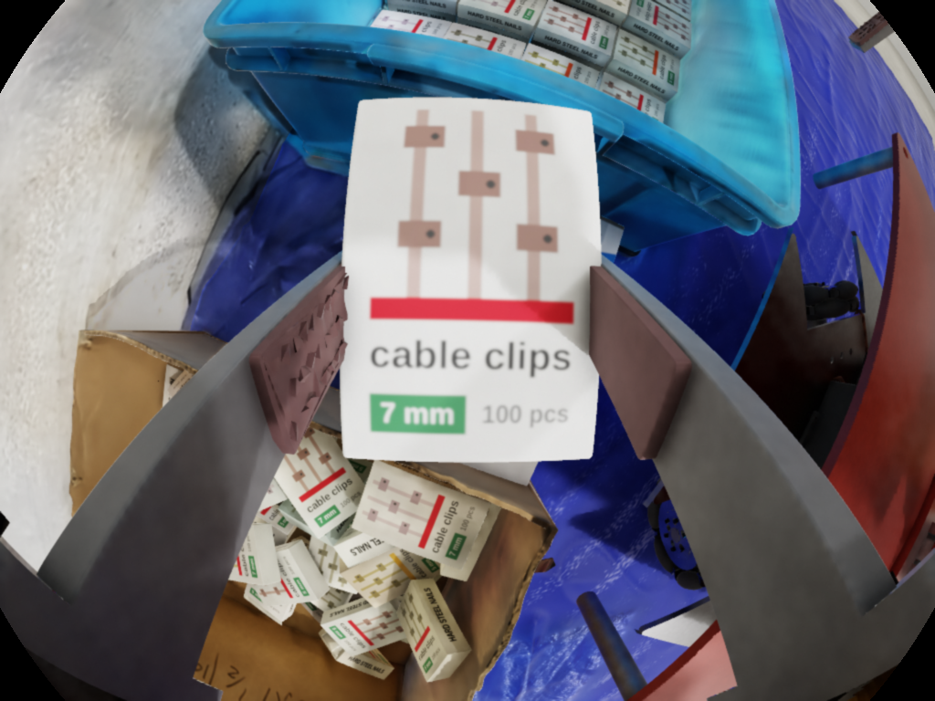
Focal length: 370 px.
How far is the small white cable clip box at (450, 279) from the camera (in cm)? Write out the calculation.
Real span ~ 5.6 cm
Endpoints: (348, 278), (589, 282)
Span in pixels = sqrt((589 - 348)**2 + (282 - 278)**2) = 241 px
Depth = focal length * real span / span in pixels = 370 * 5.6 / 241 = 8.6 cm
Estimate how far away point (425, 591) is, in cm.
30.1
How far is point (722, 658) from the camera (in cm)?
13.7
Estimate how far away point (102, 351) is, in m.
0.20
